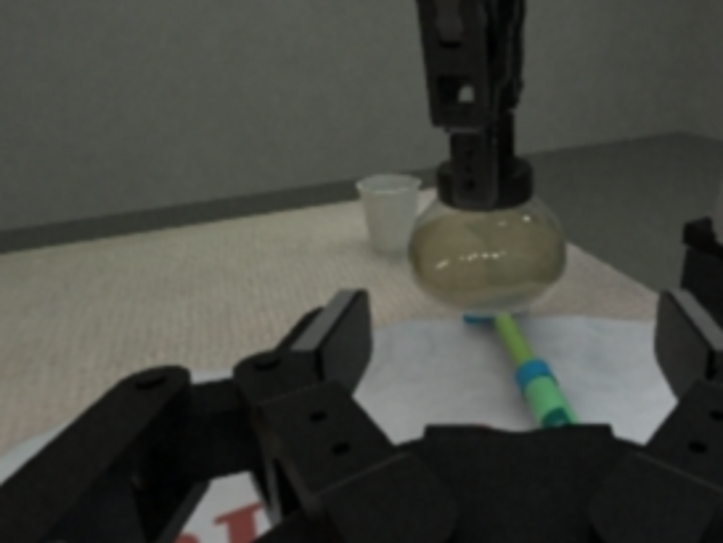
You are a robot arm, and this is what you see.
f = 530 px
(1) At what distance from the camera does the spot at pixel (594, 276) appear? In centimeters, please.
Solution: ~53.0 cm
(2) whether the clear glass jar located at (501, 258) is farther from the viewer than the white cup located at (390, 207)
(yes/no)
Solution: No
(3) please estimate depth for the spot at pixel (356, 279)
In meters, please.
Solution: ~0.595 m
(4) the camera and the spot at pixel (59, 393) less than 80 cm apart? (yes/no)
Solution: Yes
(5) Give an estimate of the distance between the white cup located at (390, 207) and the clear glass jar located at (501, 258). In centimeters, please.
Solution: ~34.8 cm
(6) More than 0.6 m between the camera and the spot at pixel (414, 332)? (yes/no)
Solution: No
